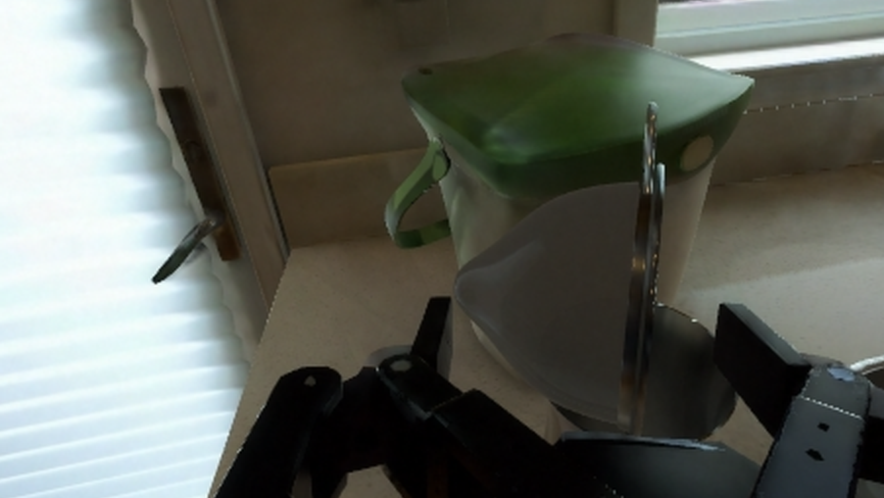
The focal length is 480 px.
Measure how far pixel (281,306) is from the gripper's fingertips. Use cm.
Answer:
about 42.3 centimetres
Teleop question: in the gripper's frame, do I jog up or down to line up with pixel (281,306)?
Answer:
down
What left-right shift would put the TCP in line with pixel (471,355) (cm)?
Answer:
5.0 centimetres to the left
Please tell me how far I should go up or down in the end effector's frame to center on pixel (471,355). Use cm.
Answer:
15.5 centimetres down
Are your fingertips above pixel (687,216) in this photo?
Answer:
no
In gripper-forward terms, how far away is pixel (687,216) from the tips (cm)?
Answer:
about 20.2 centimetres
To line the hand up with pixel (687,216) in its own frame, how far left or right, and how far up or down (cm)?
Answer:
11.6 centimetres to the right; 2.1 centimetres down
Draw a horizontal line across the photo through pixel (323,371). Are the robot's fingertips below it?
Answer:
no
